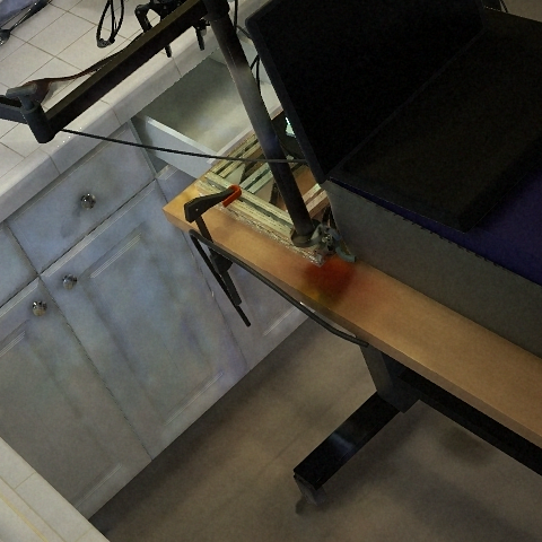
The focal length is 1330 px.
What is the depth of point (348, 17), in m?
1.750
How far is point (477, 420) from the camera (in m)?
2.593
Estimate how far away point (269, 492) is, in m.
2.919
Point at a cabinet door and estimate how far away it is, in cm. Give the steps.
Location: (148, 357)
Edge pixels: (89, 358), (207, 285)
Apparent size = √((207 - 89)² + (358 - 285)²) = 139 px
True size ≈ 30.8 cm
Depth = focal length · true size / apparent size = 1330 · 30.8 / 139 = 294.7 cm
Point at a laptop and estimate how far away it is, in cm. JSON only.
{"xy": [455, 68], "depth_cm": 189.8}
